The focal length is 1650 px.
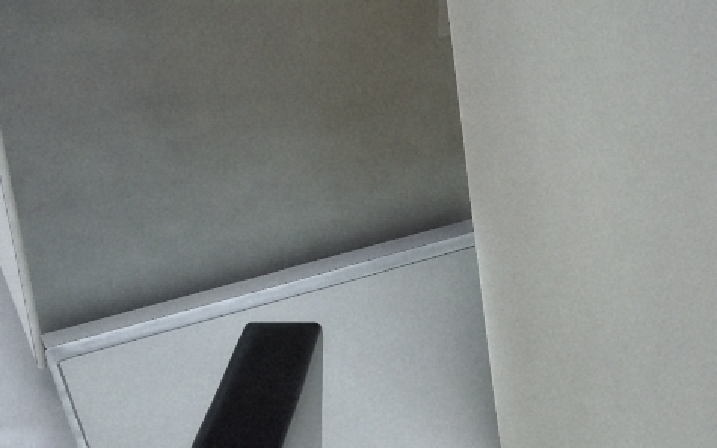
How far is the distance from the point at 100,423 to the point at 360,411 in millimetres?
43

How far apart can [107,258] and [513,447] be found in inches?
3.26

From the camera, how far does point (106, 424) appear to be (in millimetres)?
279

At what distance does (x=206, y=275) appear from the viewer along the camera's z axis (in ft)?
0.998

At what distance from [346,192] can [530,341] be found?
81 mm

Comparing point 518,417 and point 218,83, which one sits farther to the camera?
point 218,83

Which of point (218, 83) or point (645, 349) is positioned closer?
point (645, 349)

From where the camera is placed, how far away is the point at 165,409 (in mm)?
282

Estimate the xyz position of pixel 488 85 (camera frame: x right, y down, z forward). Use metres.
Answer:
(0.016, -0.018, 0.208)

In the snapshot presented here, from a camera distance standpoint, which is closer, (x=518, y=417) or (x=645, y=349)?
(x=645, y=349)

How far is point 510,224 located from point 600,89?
0.034 metres

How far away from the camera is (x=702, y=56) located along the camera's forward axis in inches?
7.16

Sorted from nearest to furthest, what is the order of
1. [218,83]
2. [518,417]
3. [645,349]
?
1. [645,349]
2. [518,417]
3. [218,83]

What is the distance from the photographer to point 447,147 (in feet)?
1.011

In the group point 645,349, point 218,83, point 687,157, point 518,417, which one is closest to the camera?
point 687,157

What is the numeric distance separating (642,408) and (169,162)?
10.1 cm

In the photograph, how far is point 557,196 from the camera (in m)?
0.208

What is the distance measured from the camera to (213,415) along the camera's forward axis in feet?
0.445

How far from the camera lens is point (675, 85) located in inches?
7.31

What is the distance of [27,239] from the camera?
285 mm

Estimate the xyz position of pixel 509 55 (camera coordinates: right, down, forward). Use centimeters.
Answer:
(1.8, -2.1, 20.0)

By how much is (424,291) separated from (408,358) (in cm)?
1.8

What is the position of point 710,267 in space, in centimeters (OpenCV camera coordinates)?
(4.4, 0.6, 20.3)
